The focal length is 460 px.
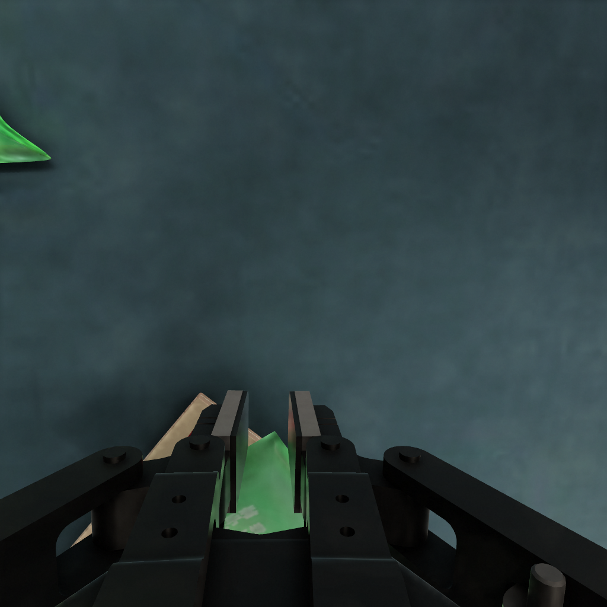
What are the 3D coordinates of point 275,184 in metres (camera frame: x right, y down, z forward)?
(-0.012, -0.053, 0.202)

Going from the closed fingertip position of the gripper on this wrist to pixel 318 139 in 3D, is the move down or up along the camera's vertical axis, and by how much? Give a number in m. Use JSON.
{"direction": "up", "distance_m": 0.112}

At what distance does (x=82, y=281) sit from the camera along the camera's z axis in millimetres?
205

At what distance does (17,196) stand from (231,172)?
93 mm

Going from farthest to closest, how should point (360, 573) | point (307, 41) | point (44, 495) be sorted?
point (307, 41) > point (44, 495) > point (360, 573)

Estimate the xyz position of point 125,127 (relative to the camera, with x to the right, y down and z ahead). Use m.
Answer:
(-0.076, -0.075, 0.195)

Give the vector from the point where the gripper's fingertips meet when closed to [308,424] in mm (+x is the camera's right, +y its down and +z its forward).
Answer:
(13, -7, -24)

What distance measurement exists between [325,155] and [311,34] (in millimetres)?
49

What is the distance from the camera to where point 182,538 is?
7.1cm

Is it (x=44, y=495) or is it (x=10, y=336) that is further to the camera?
(x=10, y=336)

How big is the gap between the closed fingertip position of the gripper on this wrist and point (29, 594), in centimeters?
7.9

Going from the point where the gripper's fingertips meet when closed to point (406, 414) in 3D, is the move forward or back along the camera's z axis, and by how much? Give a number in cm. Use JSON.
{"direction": "forward", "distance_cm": 7.2}

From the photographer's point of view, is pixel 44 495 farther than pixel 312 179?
No

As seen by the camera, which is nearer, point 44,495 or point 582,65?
point 44,495

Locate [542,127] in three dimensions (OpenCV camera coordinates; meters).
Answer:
(0.106, -0.078, 0.203)

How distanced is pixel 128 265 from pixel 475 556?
0.175m

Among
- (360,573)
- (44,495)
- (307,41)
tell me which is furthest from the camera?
(307,41)

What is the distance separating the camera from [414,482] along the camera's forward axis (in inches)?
3.89

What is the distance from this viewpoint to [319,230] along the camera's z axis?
20.6cm

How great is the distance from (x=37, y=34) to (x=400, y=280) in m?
0.185

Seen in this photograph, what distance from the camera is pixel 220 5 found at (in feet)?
0.620

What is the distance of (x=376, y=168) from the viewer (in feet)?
0.665

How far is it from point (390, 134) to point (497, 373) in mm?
123

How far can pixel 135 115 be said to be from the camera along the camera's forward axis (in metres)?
0.195

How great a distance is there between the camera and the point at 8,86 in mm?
191

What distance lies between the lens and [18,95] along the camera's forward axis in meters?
0.191

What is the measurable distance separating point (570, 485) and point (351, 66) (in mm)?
229
